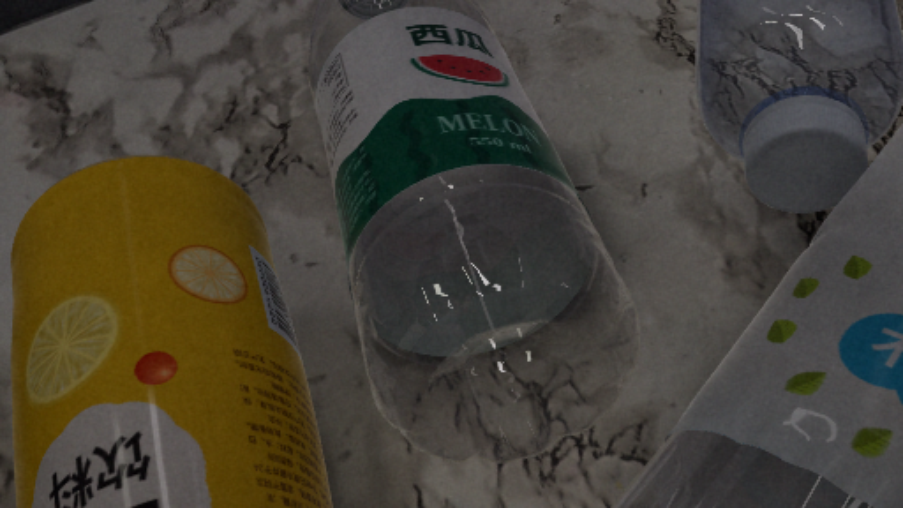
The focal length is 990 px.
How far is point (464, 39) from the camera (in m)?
0.28
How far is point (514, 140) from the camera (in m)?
0.24
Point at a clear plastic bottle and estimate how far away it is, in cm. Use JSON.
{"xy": [492, 327], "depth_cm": 20.3}
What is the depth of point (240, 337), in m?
0.22
